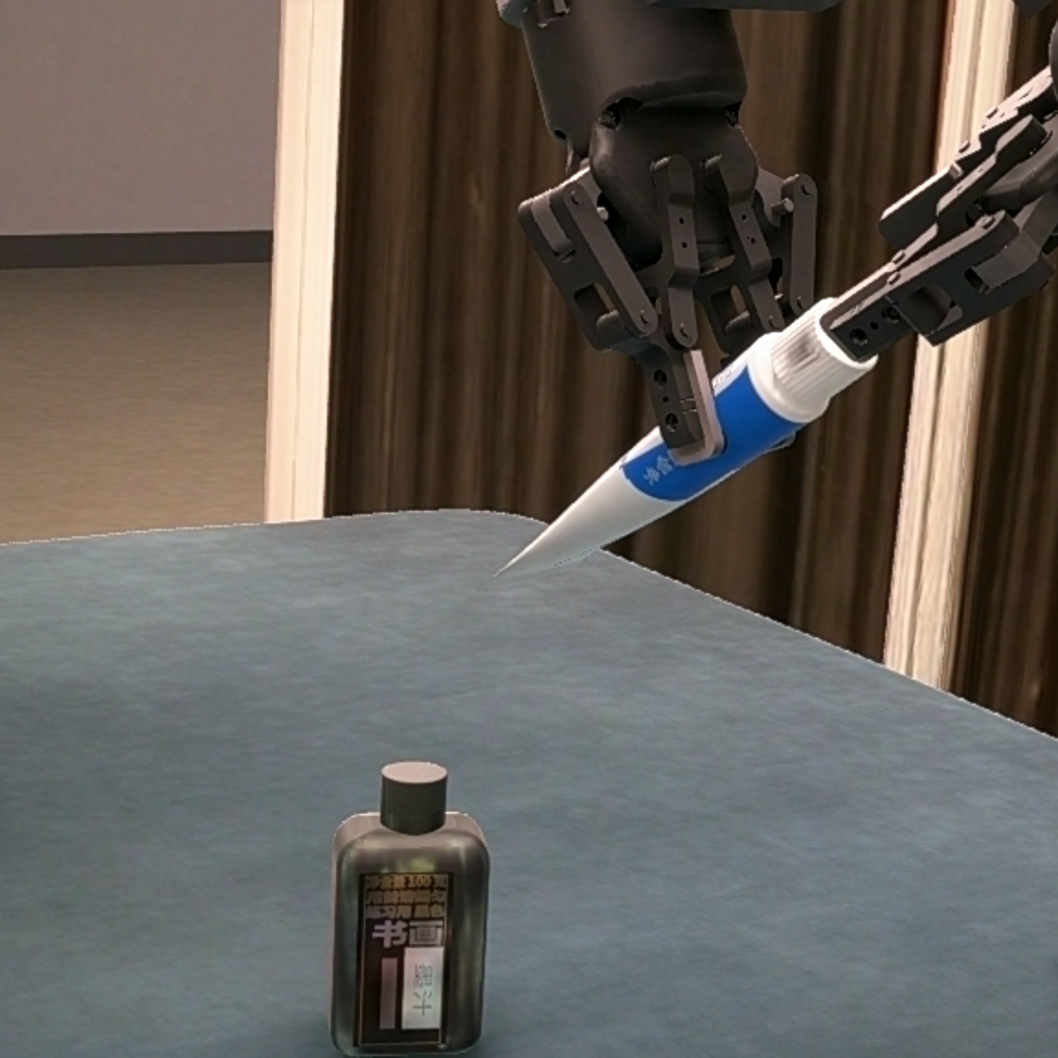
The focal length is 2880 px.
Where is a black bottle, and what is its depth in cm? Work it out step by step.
Pixel: (414, 985)
Edges: (330, 907), (488, 912)
Apparent size = sqrt((488 - 330)^2 + (912 - 907)^2) = 158 px
Physical size: about 5.0 cm
Distance = focal length * physical size / apparent size = 2880 * 5.0 / 158 = 91.1 cm
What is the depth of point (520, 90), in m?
1.95
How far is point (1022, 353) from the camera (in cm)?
187.7
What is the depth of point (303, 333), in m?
2.01
